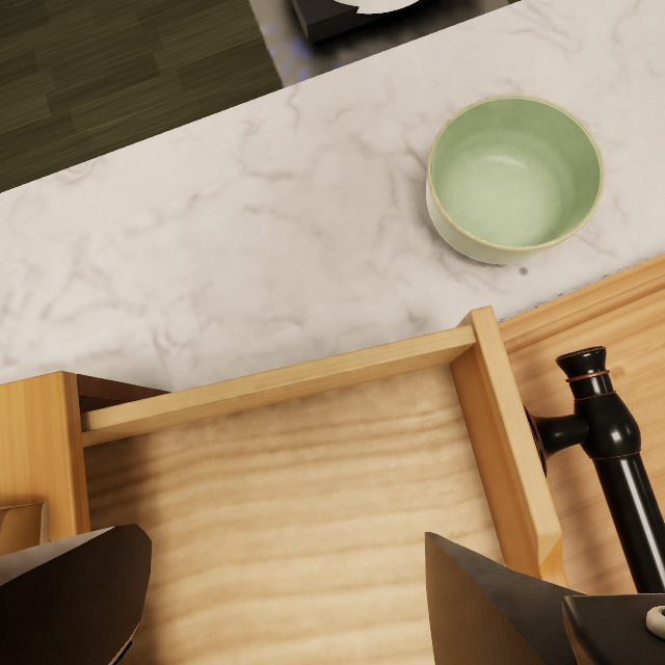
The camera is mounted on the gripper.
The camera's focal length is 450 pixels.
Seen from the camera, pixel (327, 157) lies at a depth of 14.7in.
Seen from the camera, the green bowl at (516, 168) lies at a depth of 13.9in.
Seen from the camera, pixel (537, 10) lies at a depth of 15.4in.
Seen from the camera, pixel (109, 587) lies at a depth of 2.9in.
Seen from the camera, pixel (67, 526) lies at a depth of 7.9in.
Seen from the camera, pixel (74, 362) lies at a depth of 13.8in.
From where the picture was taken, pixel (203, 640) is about 10.8in away.
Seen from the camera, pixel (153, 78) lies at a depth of 58.5in.
